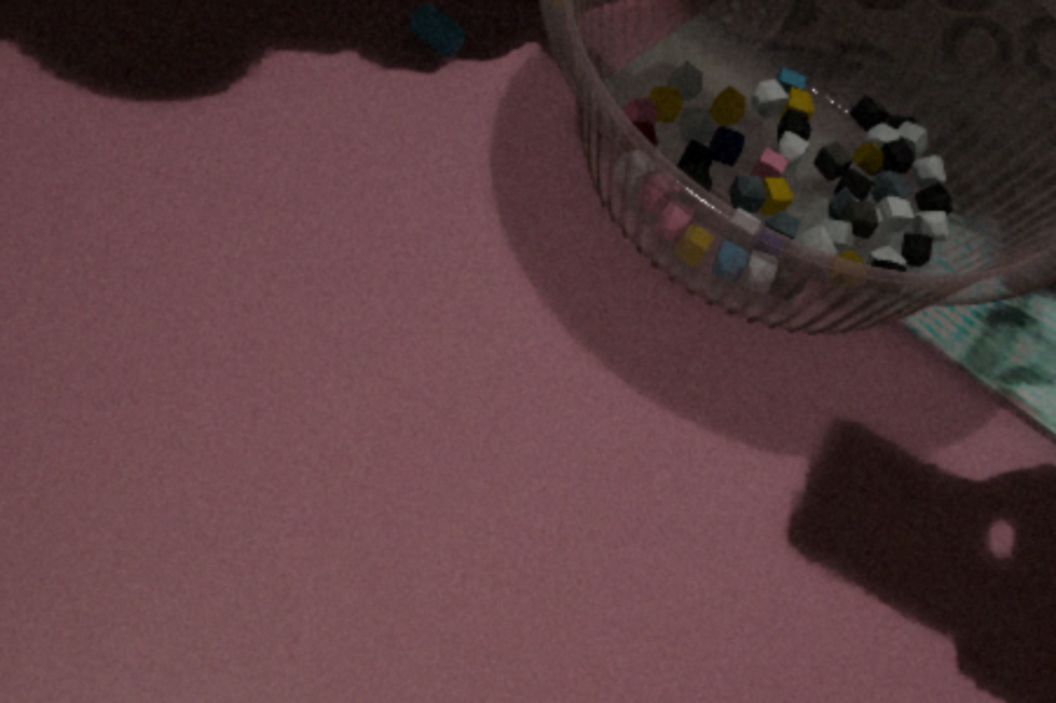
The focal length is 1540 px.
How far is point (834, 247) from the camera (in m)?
0.431
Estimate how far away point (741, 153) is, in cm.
44.1
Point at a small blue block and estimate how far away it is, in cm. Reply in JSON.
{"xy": [443, 38], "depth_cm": 43.7}
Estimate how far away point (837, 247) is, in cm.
43.1
